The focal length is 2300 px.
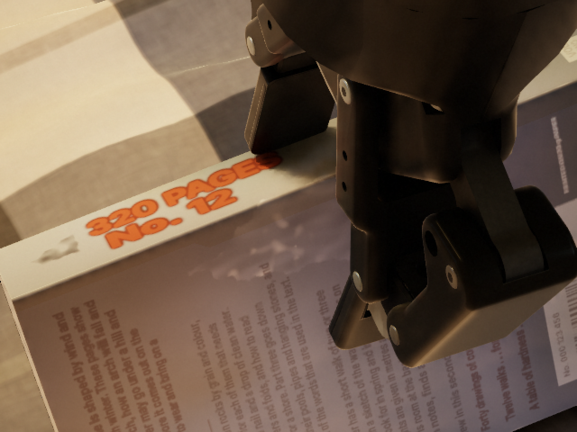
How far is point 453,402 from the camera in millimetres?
642

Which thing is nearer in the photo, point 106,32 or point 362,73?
point 362,73

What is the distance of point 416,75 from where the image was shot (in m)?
0.46

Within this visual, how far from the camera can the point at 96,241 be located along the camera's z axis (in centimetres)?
58.8

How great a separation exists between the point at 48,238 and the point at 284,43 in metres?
0.10

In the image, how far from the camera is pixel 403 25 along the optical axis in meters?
0.45

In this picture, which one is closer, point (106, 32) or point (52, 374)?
point (52, 374)

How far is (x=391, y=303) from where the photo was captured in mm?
538

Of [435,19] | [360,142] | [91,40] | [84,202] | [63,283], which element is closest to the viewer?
[435,19]

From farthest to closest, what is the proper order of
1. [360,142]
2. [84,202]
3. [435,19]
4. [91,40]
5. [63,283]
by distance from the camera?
1. [91,40]
2. [84,202]
3. [63,283]
4. [360,142]
5. [435,19]

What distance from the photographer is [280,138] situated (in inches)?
23.60

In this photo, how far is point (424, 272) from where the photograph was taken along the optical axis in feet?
1.75

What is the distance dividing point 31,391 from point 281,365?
118 mm

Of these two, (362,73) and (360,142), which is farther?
(360,142)

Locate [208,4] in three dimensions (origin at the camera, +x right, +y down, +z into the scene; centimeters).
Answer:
(-2.9, -7.7, 84.0)

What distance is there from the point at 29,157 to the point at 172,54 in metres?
0.08

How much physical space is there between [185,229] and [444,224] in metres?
0.12

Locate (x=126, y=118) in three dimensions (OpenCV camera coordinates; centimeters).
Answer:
(-5.6, -3.4, 79.3)

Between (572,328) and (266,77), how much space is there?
0.422 ft

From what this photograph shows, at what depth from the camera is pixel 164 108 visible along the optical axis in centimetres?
79.5

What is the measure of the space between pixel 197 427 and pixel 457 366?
7.5 centimetres

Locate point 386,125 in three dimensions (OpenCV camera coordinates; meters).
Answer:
(0.021, -0.020, 0.501)

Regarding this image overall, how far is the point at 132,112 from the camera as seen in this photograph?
2.606 ft
